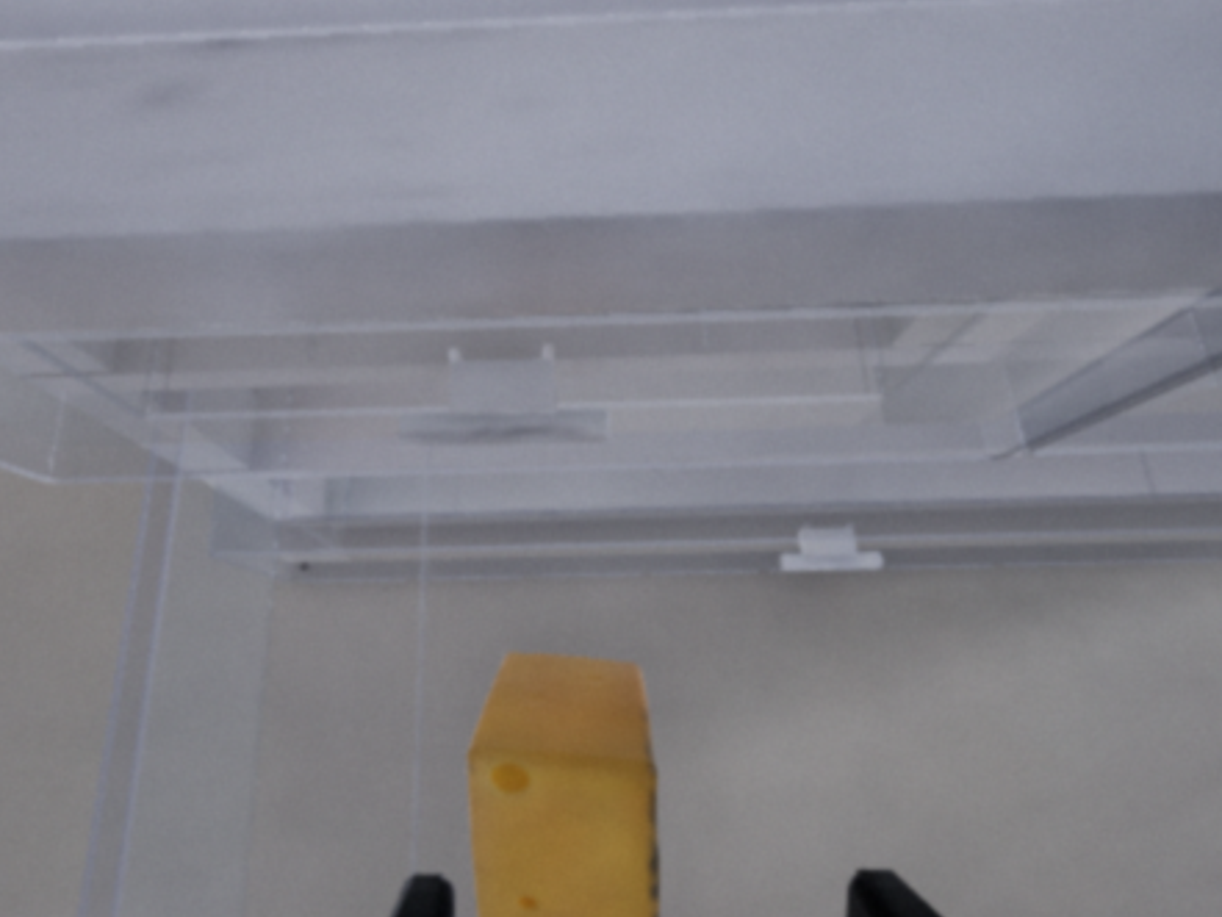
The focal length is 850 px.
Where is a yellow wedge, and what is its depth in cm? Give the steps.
Position in the image: (586, 741)
Edge pixels: (471, 854), (659, 847)
Size in pixels = sqrt((659 - 471)^2 + (854 - 847)^2) = 188 px
Real size ≈ 3.3 cm
Distance = focal length * real size / size in pixels = 850 * 3.3 / 188 = 14.9 cm
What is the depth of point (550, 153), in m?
0.07
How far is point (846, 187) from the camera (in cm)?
6.8
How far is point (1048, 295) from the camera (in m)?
0.08
